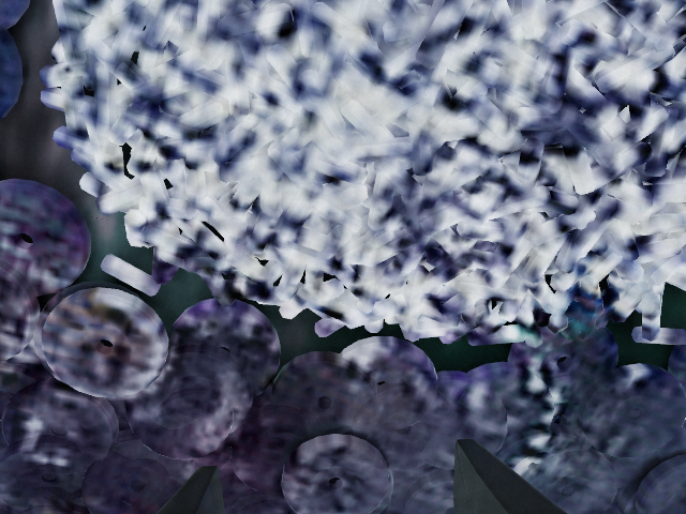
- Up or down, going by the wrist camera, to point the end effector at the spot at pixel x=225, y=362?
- Up from the camera's view.
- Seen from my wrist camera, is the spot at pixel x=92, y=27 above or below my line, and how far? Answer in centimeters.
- Move 7.4 cm up.
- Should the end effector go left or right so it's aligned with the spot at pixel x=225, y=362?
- It's left for the spot at pixel x=225, y=362.
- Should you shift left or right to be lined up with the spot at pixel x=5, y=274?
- I'm going with left.
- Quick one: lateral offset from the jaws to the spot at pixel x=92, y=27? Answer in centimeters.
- 3.3 cm left, approximately.
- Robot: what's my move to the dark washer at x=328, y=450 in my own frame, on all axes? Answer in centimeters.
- Go 0.1 cm left, 0.2 cm up and 0.5 cm forward.
